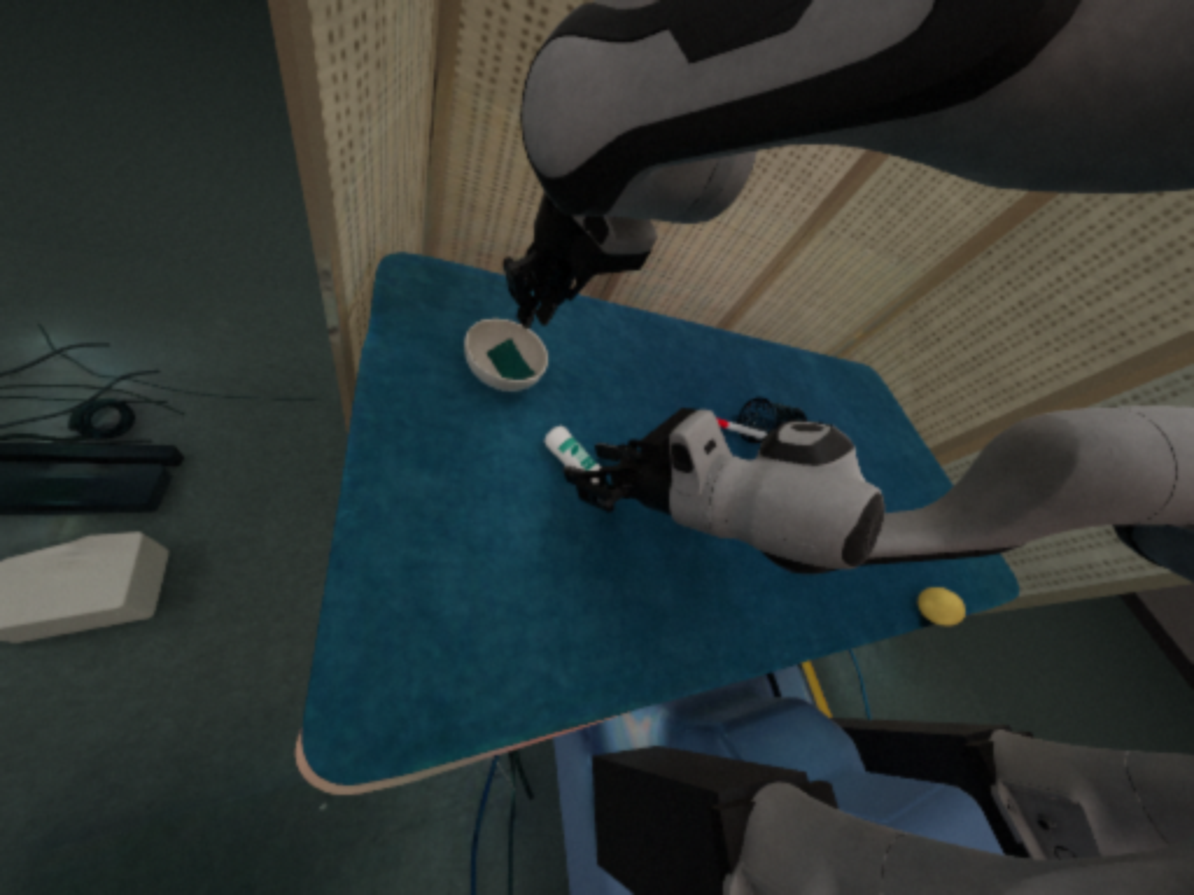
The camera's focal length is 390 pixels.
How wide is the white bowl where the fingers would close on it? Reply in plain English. Around 11.9 cm, I'd say.
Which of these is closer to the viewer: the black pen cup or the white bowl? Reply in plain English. Should be the white bowl.
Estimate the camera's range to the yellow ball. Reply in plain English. 68.0 cm from the camera.
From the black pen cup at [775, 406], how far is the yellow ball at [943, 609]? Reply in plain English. It comes to 45.8 cm.
